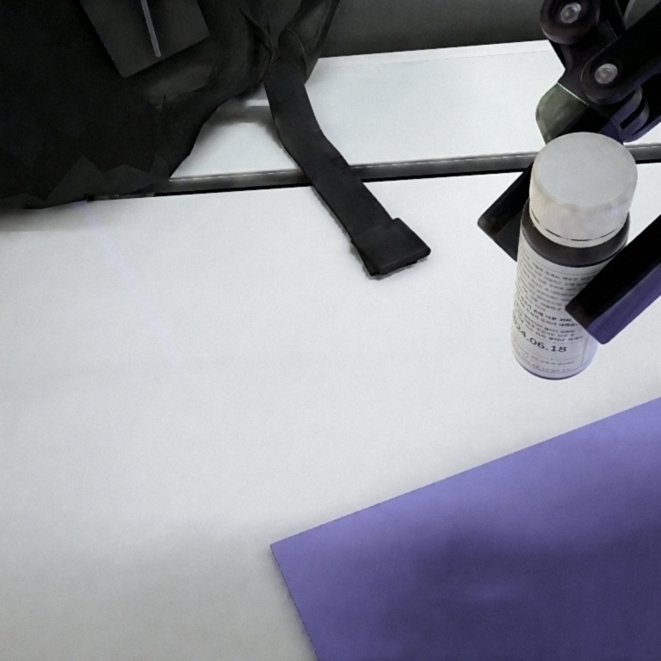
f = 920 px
Can you tell how far the spot at pixel (577, 233) is from the camera? (in inches) Return JSON.
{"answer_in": 7.5}
How distant is the spot at pixel (352, 519) from the spot at pixel (205, 507)? (in inches) Return JSON.
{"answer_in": 2.3}
Let me know whether the spot at pixel (352, 519) is farther from the camera than 7 in. Return JSON.
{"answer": true}
